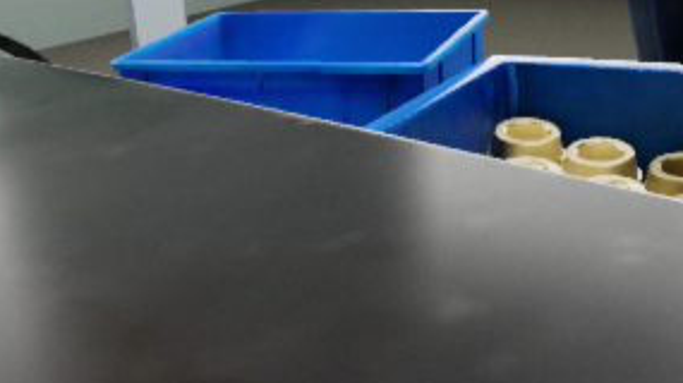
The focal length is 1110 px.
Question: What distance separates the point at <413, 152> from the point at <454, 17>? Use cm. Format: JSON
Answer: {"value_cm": 93.2}

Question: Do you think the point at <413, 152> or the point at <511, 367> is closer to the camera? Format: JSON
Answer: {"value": "point at <511, 367>"}

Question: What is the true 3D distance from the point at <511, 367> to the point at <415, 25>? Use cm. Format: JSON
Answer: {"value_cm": 104.9}

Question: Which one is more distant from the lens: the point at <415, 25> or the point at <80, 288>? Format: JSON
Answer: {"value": "point at <415, 25>"}

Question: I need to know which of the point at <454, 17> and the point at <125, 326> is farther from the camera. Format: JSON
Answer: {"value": "point at <454, 17>"}

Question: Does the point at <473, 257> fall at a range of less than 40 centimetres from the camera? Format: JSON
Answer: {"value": true}

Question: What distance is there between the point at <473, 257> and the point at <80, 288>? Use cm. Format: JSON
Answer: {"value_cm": 7.3}

